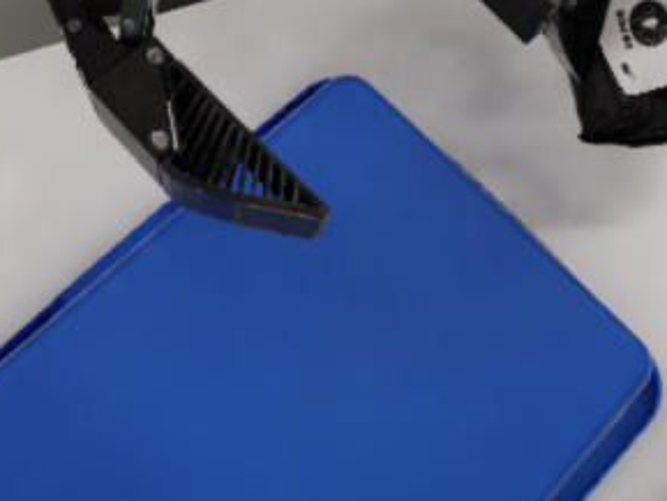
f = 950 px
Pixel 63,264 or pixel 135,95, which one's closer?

Pixel 135,95

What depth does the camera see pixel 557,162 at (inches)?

20.3 in

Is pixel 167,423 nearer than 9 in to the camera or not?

No

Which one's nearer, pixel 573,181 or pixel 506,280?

Pixel 506,280

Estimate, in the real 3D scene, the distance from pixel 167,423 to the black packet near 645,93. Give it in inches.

10.8 in

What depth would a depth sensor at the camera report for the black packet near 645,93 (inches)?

18.3 in

